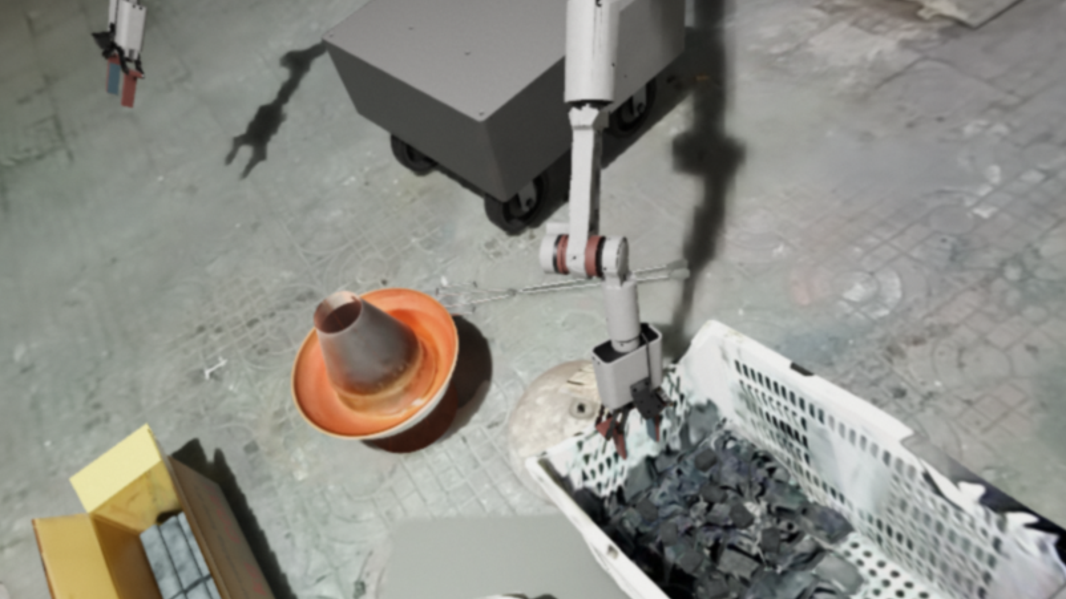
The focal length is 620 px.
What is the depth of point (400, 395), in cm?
110.1
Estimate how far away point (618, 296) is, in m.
0.695
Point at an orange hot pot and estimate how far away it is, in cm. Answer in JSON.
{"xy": [407, 345], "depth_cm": 108.6}
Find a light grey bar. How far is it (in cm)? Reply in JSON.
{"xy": [174, 529], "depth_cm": 122.0}
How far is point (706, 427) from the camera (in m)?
1.038
